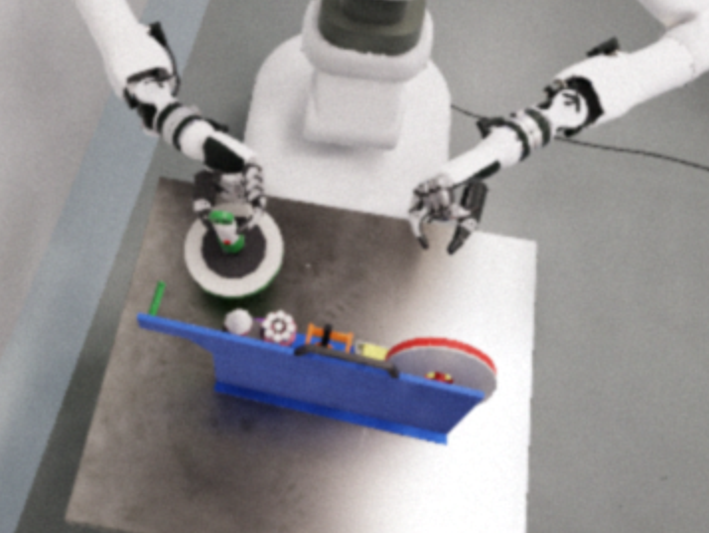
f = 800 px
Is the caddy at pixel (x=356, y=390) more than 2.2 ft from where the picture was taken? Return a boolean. true
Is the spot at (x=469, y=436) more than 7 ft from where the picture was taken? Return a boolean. false
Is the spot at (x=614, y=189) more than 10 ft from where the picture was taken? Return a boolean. false
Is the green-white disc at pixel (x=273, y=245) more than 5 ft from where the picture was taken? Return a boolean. false
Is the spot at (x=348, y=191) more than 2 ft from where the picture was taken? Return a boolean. true
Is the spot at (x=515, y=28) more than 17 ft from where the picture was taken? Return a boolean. false
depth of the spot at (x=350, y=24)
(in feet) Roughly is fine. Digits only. 5
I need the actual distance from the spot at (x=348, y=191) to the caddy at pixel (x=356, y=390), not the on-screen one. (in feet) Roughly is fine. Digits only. 3
